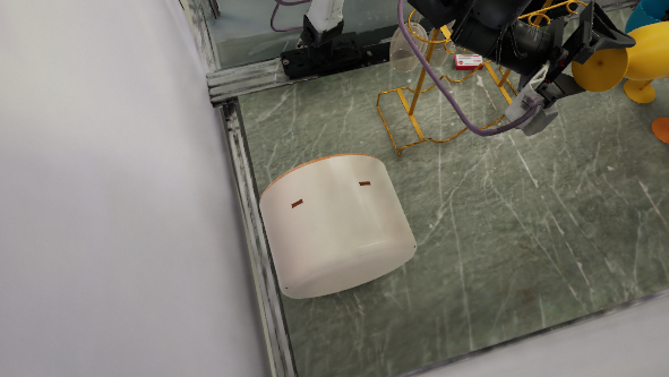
[INFO] depth of the gold wine glass rack at (413, 121): 93 cm
[INFO] which nearer the spot at (537, 190) or the spot at (74, 239): the spot at (74, 239)
[INFO] distance from the gold wine glass rack at (413, 121) to the spot at (42, 191): 78 cm
[INFO] closest to lens, the spot at (416, 267) or the spot at (42, 191): the spot at (42, 191)
[INFO] estimated depth of the spot at (667, 339): 24 cm
